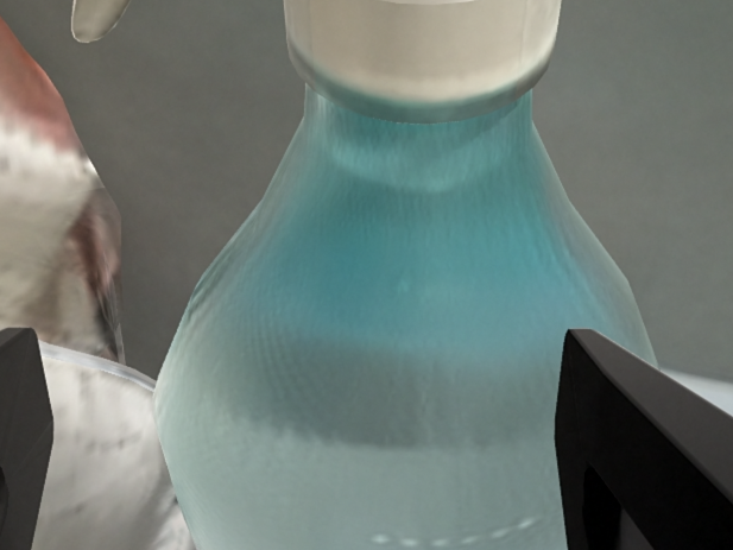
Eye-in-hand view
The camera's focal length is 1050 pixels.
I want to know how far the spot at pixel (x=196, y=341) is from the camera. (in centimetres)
The camera is 16.9 centimetres from the spot at pixel (x=196, y=341).
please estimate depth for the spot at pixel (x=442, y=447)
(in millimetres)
It's about 161 millimetres away.
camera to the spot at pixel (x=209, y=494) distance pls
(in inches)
The depth is 7.2 inches.
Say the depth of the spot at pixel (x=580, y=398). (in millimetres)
99 millimetres or so.
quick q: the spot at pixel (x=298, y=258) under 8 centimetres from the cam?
no
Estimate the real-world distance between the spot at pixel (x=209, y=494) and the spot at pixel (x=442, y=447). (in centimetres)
Straight line: 4.6 centimetres.
